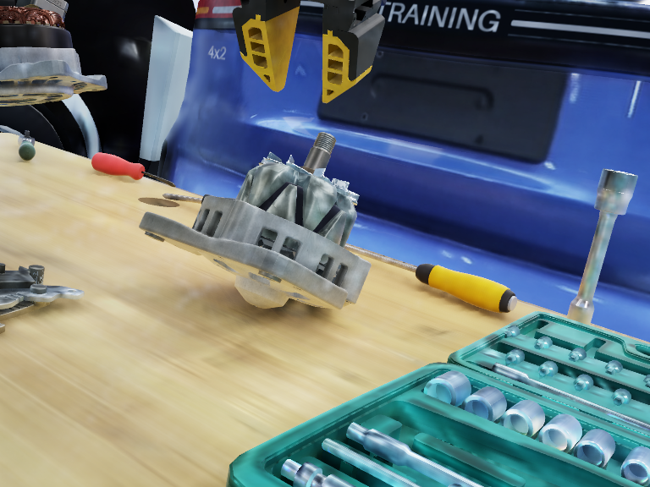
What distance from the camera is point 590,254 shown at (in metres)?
0.611

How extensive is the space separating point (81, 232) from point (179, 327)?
0.238 meters

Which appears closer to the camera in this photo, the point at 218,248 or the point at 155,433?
the point at 155,433

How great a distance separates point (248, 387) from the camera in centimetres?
37.8

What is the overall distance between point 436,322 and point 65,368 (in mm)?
314

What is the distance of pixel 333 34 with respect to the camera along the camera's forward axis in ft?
1.449

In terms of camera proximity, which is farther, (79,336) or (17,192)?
(17,192)

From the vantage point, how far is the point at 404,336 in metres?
0.516

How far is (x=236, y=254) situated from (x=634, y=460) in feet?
0.823

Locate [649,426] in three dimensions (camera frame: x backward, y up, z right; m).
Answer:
(-0.361, -0.099, 0.175)

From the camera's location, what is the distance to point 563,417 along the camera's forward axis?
33.7 cm

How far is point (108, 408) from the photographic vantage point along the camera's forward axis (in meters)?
0.326

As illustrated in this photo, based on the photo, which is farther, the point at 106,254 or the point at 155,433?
the point at 106,254

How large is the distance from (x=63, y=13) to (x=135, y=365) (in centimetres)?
53.3

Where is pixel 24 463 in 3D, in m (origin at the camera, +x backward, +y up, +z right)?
(-0.271, -0.089, -0.122)

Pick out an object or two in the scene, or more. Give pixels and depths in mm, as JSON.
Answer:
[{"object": "yellow handled screwdriver", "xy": [475, 287], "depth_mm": 630}, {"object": "grey alternator component", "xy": [291, 227], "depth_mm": 452}, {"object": "silver extension bar", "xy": [613, 188], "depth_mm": 586}, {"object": "rectifier plate", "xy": [24, 281], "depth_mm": 425}, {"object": "silver finned rotor", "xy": [319, 172], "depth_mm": 492}]

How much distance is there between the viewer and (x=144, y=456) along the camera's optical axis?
0.292m

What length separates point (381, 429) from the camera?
0.314 m
